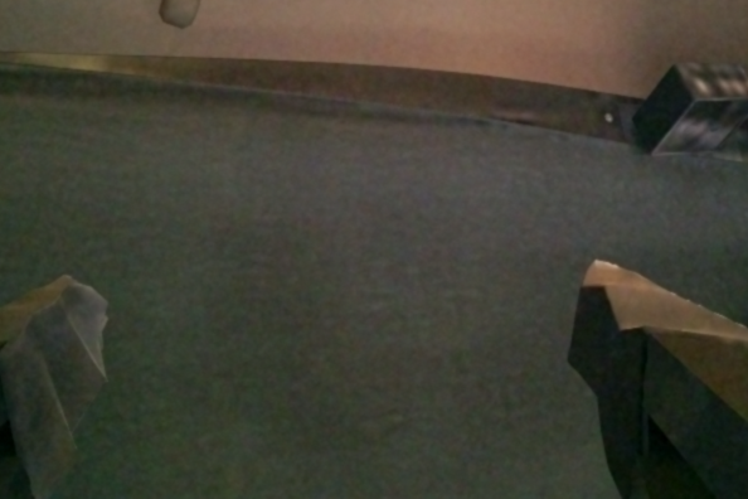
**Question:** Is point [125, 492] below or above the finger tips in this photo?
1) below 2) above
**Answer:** 1)

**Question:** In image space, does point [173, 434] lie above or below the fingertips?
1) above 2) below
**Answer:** 2)

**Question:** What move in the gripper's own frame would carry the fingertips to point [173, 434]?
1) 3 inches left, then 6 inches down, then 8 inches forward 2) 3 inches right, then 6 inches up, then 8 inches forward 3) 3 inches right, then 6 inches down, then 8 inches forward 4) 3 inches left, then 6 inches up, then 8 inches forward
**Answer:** 1)

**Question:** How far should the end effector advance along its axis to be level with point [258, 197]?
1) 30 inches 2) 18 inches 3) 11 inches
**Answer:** 3)

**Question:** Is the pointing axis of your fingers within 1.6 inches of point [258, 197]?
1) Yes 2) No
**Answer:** 2)

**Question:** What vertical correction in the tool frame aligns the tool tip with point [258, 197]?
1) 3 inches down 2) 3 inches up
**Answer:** 1)

